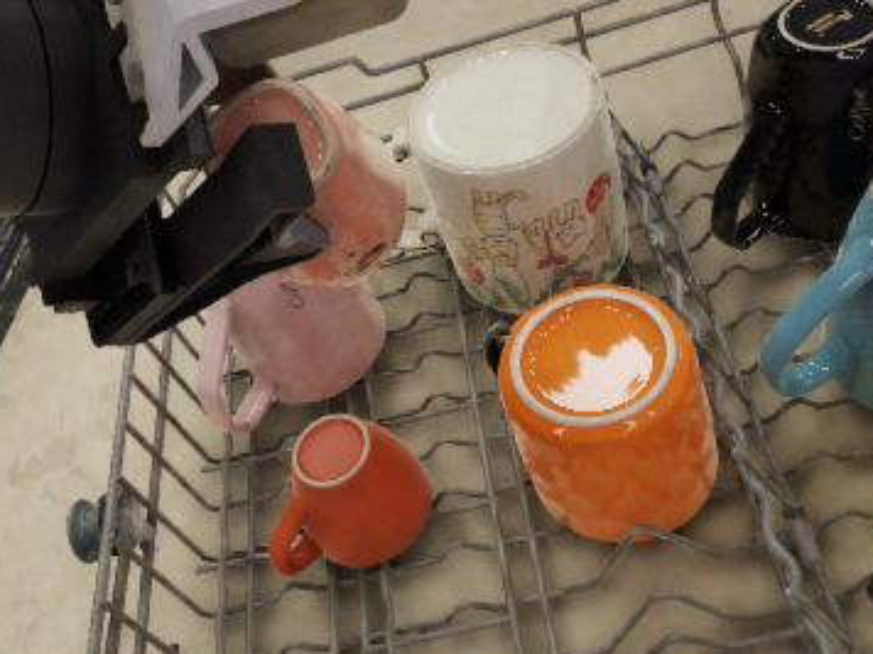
### gripper aperture needed for the small red orange cup @ (346, 513)? Answer in inches.
2.6 inches

### Tell me: the orange cup @ (648, 432) or the large white cup @ (479, 143), which is nearer the camera?
the orange cup

